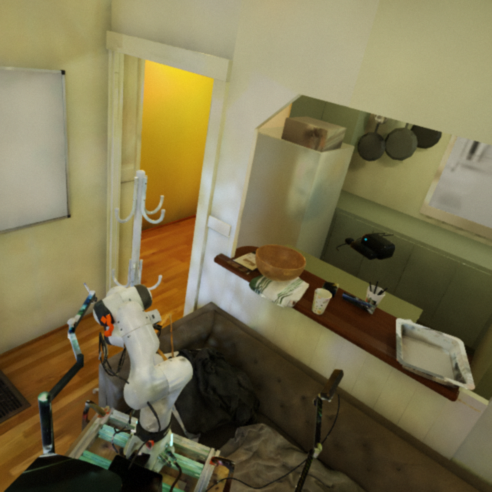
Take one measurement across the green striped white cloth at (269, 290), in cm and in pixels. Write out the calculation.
Physical size ≈ 28.6 cm
Endpoints: (251, 289), (304, 292)
Size in pixels = √((304 − 251)² + (292 − 289)²) = 53 px
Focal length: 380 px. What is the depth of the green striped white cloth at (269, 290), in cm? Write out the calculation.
Distance = focal length × physical size / size in pixels = 380 × 28.6 / 53 = 205.1 cm
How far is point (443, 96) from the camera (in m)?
1.394
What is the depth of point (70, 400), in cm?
244.4
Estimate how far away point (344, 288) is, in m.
2.503
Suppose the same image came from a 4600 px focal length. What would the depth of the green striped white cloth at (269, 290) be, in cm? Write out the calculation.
Distance = focal length × physical size / size in pixels = 4600 × 28.6 / 53 = 2482.3 cm
